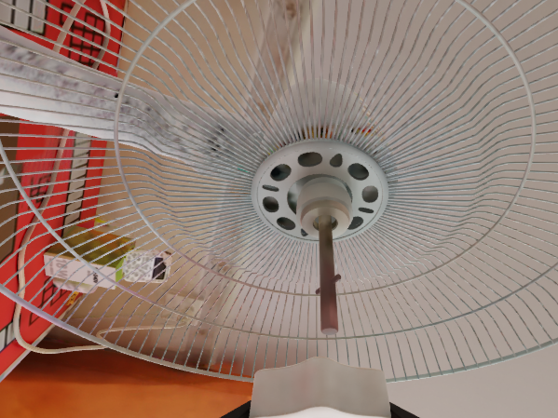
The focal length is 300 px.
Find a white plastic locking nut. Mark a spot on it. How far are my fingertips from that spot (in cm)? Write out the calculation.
Where the fingertips would meet: pixel (318, 417), depth ≈ 12.4 cm
White plastic locking nut: pixel (297, 397), depth ≈ 10.5 cm
Ahead = object depth - fingertip depth = 10.5 - 12.4 = -1.9 cm
Right of the fingertips ≈ -0.8 cm
Down from the fingertips ≈ -2.3 cm
Total distance = √(ahead² + right² + down²) = √((-1.9)² + (-0.8)² + (-2.3)²) = 3.1 cm
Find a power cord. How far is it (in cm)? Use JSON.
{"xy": [31, 347], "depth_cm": 52.7}
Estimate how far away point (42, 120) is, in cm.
24.2
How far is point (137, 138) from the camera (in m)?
0.237
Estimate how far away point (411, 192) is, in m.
0.208
